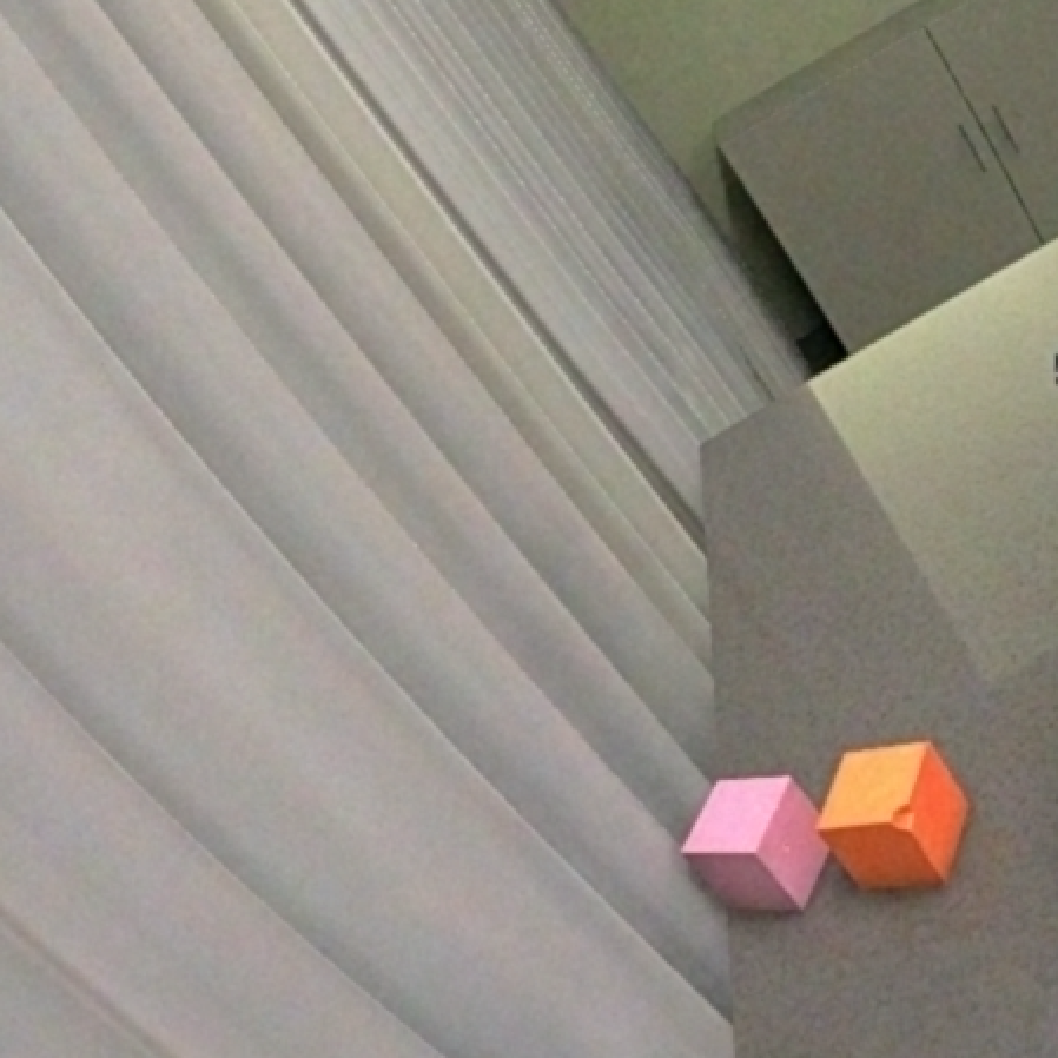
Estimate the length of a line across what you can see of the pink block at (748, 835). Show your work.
Physical size: about 8.5 cm
Opposite edges: (702, 811), (819, 873)
Apparent size = sqrt((819 - 702)^2 + (873 - 811)^2) = 132 px
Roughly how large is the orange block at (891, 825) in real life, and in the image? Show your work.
Physical size: about 8.4 cm
Opposite edges: (888, 747), (895, 885)
Apparent size = sqrt((895 - 888)^2 + (885 - 747)^2) = 138 px
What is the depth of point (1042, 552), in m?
0.84
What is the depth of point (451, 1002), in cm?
46.4
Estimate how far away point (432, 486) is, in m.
0.70
